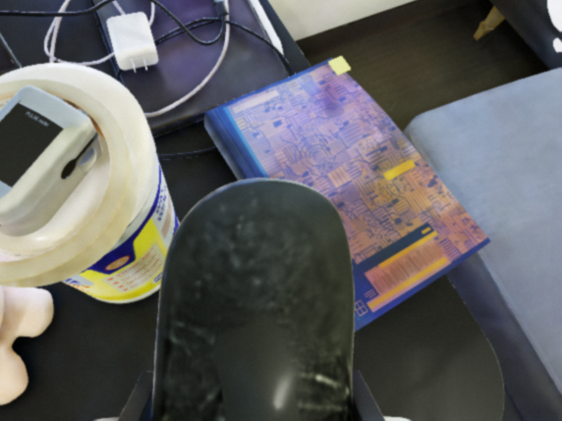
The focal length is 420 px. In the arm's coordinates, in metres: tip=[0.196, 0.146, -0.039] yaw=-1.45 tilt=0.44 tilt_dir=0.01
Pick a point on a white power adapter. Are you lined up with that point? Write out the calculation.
White power adapter: pixel (135, 41)
Spot straight below the gripper: (249, 386)
Gap right in the picture ~ -0.109 m
Gap up in the picture ~ 0.320 m
Picture right, in the arm's axes = (cos(yaw), sin(yaw)) = (cos(-1.45), sin(-1.45)) = (0.121, -0.993)
Picture up, in the arm's axes = (-sin(yaw), cos(yaw)) = (0.993, 0.121)
Move = gap right * picture right + gap up * picture up = -0.109 * (0.121, -0.993) + 0.320 * (0.993, 0.121) = (0.305, 0.147) m
Goal = tip + move = (0.196, 0.146) + (0.305, 0.147) = (0.501, 0.293) m
Distance to move = sqrt(0.305**2 + 0.147**2) = 0.339 m
Lined up (within 0.02 m)? 0.339 >= 0.02, so no
